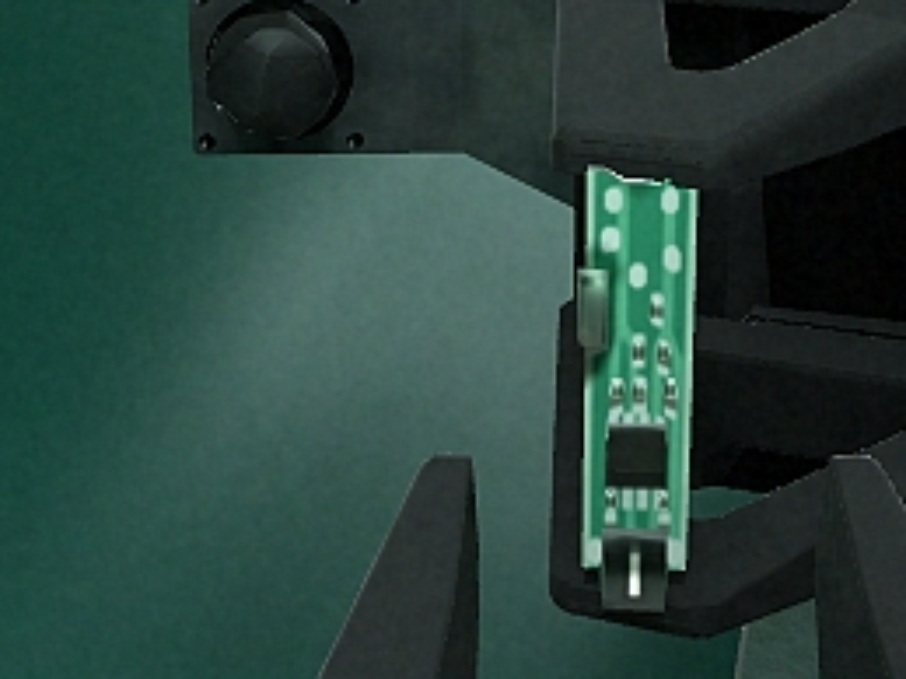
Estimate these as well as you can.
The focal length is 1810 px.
Let me know the depth of the loose circuit board at pixel (624,470). Round it.
From the lens, the loose circuit board at pixel (624,470) is about 14 cm away.

Please estimate the real-world length of the loose circuit board at pixel (624,470), taking its longest visible dimension. Round it.
The longest side of the loose circuit board at pixel (624,470) is approximately 4 cm.

